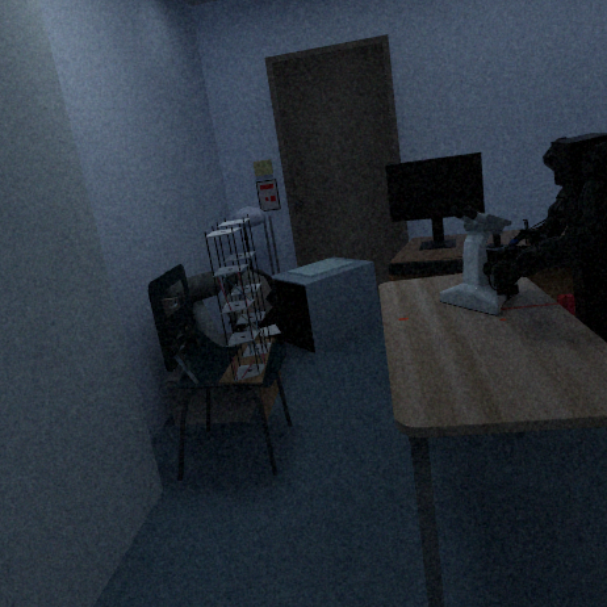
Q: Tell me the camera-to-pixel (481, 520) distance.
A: 1.81 metres
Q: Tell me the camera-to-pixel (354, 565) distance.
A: 1.71 metres
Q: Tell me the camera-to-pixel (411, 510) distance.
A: 1.91 metres
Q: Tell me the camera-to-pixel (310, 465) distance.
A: 2.28 metres
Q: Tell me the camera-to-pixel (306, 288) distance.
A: 3.33 metres
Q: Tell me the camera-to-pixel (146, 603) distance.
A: 1.70 metres
